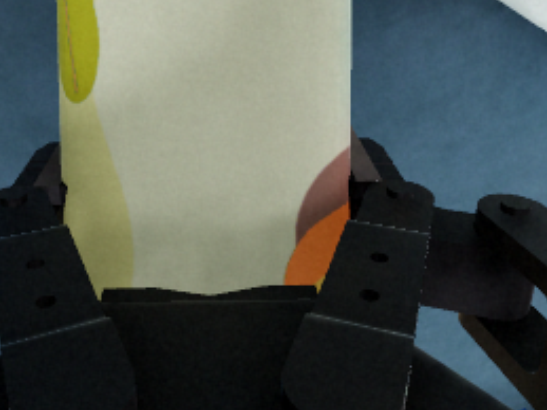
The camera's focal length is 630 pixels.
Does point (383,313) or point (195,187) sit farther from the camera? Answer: point (195,187)
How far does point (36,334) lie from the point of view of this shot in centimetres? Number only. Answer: 7
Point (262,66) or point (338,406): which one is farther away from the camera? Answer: point (262,66)
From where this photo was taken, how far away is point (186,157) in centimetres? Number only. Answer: 11
